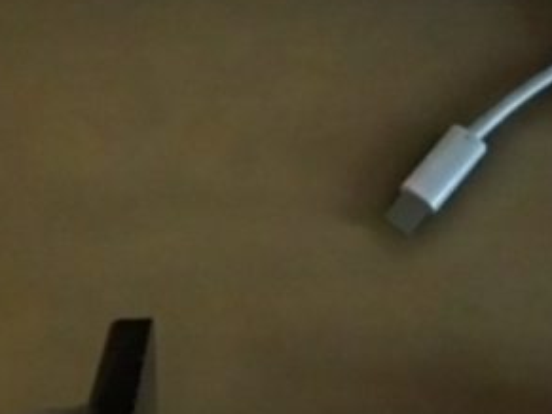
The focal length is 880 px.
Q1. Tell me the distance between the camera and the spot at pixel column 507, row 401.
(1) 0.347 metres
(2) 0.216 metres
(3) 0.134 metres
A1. 2

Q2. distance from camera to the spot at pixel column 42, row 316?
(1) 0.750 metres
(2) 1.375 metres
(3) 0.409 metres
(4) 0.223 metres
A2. 4

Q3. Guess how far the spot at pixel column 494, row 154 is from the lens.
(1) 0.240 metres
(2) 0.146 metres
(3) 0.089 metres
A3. 1

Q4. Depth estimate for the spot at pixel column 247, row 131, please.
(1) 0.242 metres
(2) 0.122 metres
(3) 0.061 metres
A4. 1

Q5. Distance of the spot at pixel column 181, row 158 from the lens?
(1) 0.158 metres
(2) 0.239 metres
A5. 2

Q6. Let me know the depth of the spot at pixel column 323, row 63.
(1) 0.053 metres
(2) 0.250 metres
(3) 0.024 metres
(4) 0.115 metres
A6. 2

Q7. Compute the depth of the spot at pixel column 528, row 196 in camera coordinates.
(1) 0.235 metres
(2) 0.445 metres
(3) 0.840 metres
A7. 1

